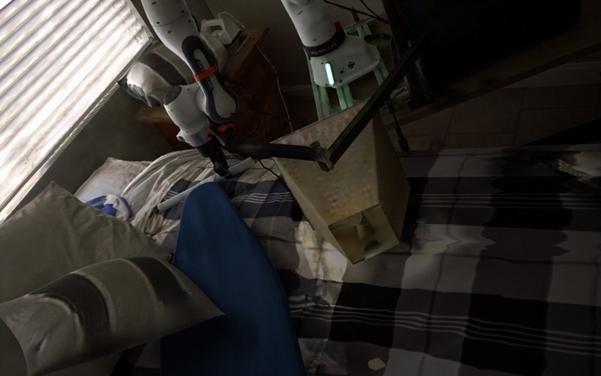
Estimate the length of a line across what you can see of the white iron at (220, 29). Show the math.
Physical span ≈ 16.7 cm
Edges: (207, 20), (235, 40)
Apparent span = sqrt((235 - 207)^2 + (40 - 20)^2) = 34 px
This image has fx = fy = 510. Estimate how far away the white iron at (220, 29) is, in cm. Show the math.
Depth = focal length * physical span / apparent span = 510 * 16.7 / 34 = 250.5 cm
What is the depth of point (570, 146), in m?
1.315
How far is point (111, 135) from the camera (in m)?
2.330
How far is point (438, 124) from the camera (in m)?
2.493
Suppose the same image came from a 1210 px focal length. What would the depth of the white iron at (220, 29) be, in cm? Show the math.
Depth = focal length * physical span / apparent span = 1210 * 16.7 / 34 = 594.3 cm
